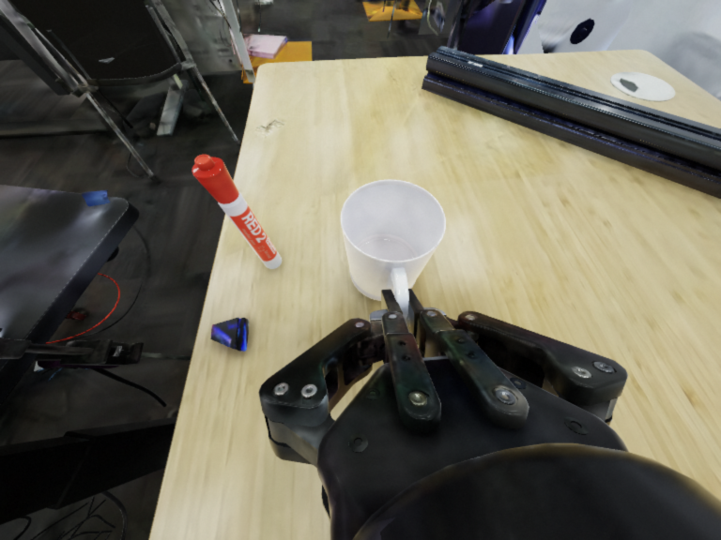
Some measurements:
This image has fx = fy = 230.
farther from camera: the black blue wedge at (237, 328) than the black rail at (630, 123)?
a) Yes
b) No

b

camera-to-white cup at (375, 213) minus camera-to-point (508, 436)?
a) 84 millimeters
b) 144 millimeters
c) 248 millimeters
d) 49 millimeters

b

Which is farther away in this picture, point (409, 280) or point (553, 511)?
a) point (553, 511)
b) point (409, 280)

b

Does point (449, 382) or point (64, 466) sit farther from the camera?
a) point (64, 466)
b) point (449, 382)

a

